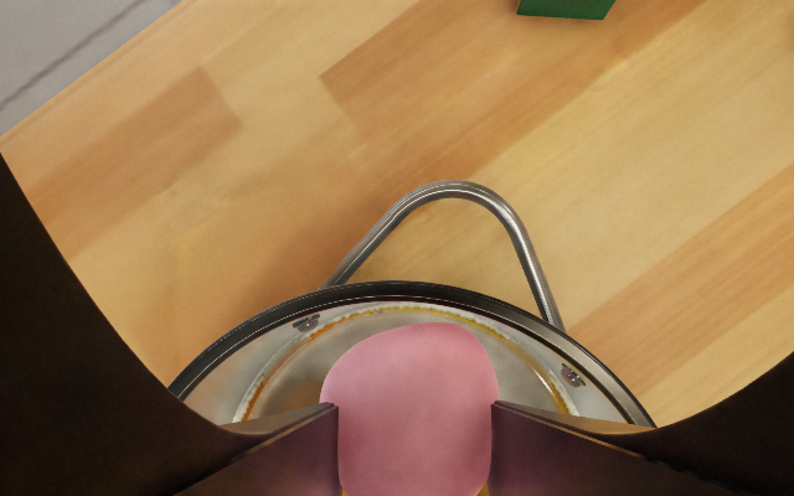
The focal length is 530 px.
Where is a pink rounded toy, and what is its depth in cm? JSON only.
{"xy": [388, 442], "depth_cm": 9.9}
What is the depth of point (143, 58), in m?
0.190
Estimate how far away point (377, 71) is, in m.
0.185
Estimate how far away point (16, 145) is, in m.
0.191
